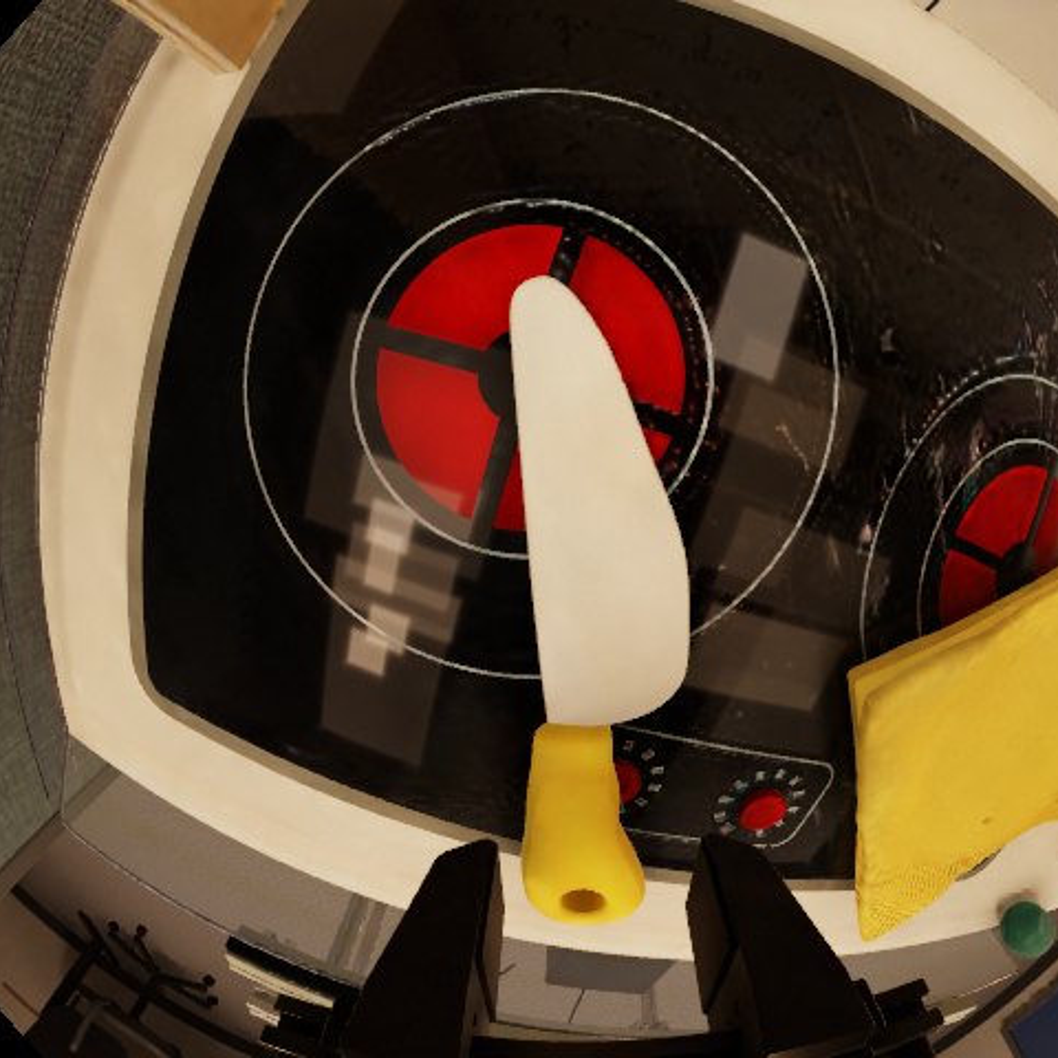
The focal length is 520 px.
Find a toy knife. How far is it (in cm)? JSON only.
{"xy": [578, 395], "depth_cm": 7.8}
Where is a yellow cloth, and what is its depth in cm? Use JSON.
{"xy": [937, 799], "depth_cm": 9.7}
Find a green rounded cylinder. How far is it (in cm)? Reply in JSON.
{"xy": [1021, 918], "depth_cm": 11.9}
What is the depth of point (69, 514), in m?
0.09
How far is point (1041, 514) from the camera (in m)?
0.09
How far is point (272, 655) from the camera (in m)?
0.09
